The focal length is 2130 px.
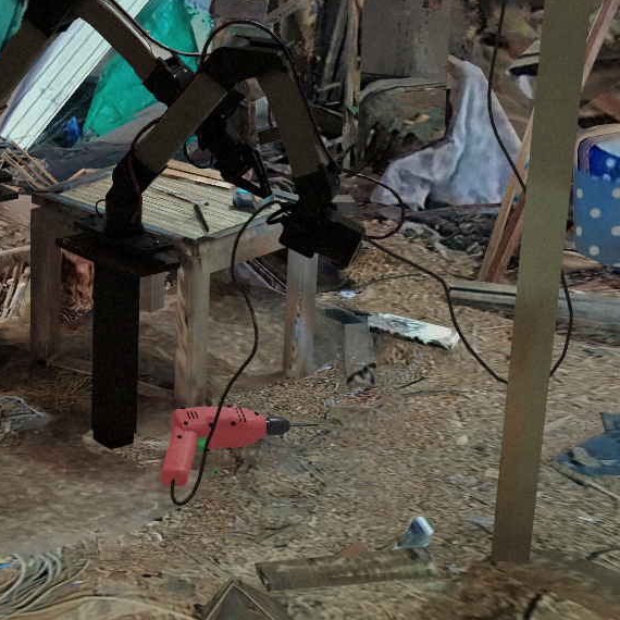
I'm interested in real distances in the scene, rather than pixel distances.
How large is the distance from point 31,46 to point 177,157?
94.0 centimetres

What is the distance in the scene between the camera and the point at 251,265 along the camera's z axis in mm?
4349

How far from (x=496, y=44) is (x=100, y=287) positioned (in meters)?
0.82

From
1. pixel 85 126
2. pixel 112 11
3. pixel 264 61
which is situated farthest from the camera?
pixel 85 126

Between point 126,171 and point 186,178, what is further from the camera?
point 186,178

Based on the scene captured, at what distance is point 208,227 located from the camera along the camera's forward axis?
3771 millimetres

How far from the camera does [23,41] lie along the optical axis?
3741 millimetres

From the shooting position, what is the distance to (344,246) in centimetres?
347.3

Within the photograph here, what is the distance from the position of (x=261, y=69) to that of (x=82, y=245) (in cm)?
42.1

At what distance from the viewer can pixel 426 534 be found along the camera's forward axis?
10.625 ft

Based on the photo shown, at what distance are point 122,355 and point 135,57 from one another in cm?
51.4

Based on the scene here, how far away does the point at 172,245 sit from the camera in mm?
3532

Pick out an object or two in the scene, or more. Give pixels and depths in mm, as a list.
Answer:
- blue scrap (596, 454): 3739 mm
- weathered plank (366, 565): 3178 mm

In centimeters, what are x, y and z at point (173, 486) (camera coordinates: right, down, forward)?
(-22.6, 29.2, 351.1)

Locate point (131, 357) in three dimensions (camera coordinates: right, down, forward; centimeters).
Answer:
(-30.7, 8.1, 364.0)

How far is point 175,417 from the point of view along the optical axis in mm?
3661

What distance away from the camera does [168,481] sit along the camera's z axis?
11.588ft

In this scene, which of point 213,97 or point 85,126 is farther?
point 85,126
